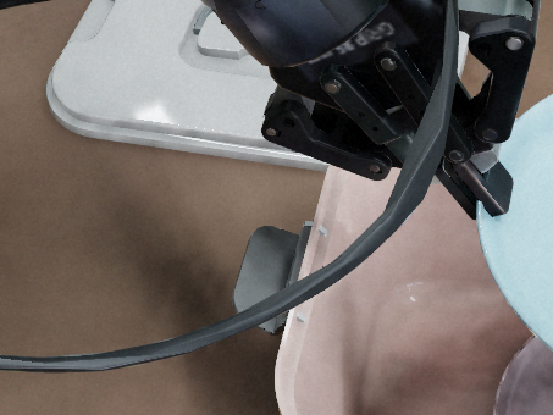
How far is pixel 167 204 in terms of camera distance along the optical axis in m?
0.745

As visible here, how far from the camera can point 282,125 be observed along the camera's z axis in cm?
42.7

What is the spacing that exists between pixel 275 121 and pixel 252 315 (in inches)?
5.87

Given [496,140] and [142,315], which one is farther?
[142,315]

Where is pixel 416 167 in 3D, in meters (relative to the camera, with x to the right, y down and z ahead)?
(0.044, -0.013, 0.323)

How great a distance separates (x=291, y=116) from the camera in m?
0.422

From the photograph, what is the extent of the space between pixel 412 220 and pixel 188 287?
166 millimetres

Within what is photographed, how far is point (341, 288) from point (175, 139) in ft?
0.832

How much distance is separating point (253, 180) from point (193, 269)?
0.089m

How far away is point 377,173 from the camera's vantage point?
1.432ft

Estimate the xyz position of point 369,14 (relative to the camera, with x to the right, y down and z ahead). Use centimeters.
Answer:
(3.2, -6.7, 35.2)

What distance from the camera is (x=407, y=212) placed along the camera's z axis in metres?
0.318

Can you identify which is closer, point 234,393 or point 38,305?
point 234,393

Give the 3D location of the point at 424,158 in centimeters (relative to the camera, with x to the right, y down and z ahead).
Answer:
(4.7, -1.6, 32.4)

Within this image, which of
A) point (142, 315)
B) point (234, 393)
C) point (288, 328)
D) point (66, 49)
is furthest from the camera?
point (66, 49)

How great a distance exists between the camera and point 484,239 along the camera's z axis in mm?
426

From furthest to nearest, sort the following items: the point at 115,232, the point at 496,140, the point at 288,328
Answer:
the point at 115,232, the point at 288,328, the point at 496,140

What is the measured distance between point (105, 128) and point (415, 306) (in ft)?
0.944

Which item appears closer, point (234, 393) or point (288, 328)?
point (288, 328)

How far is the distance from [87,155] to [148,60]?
9.8 centimetres

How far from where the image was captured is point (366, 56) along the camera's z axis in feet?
1.276

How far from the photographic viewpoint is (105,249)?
2.374ft

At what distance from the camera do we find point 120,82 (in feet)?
2.653
